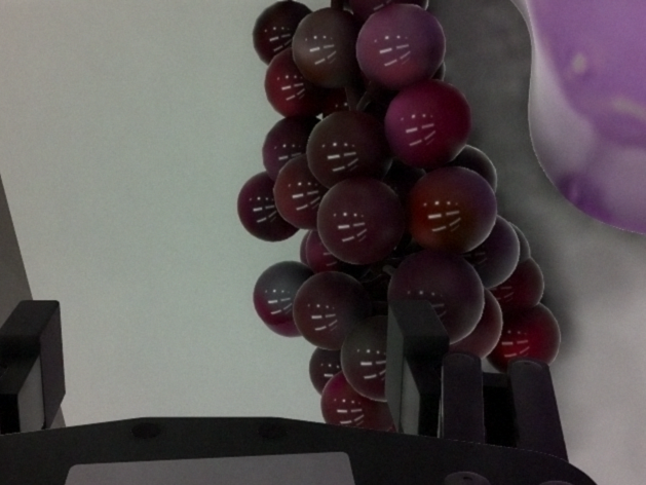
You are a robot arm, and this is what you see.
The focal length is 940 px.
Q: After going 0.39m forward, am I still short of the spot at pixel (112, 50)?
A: nope
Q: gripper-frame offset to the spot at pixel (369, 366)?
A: right: 0.029m; down: 0.011m; forward: 0.018m
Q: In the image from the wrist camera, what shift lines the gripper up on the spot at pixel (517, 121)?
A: right: 0.071m; up: 0.030m
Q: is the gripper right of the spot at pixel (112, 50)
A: yep
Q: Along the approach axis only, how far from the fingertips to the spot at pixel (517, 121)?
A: 0.073m
